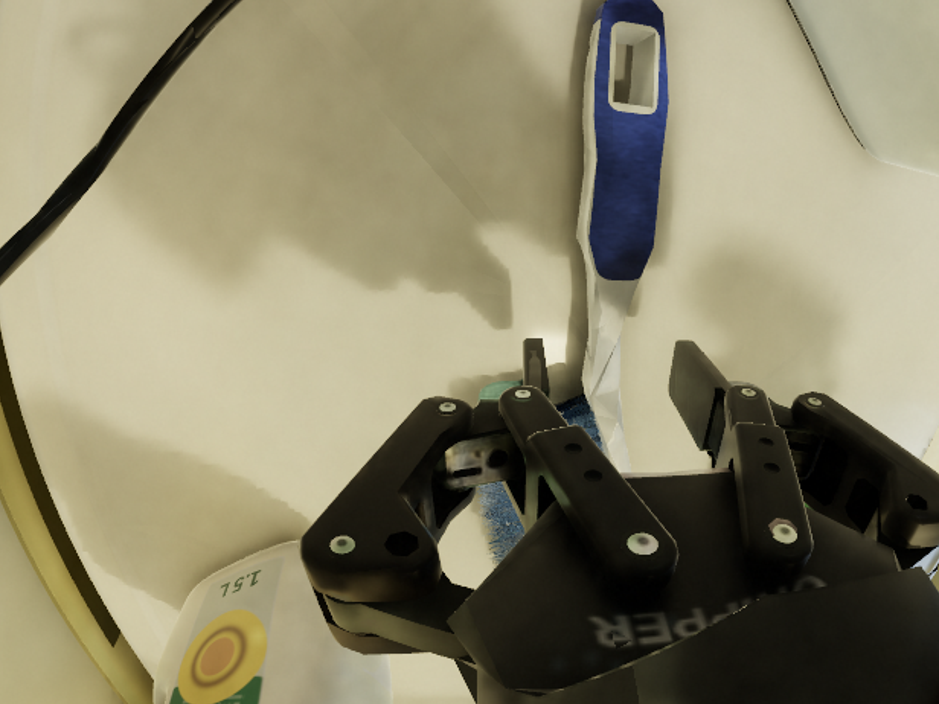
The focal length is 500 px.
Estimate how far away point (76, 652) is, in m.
0.266
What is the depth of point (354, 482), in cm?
8.9
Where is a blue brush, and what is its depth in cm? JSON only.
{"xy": [610, 139], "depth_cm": 14.9}
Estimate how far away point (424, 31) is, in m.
0.143
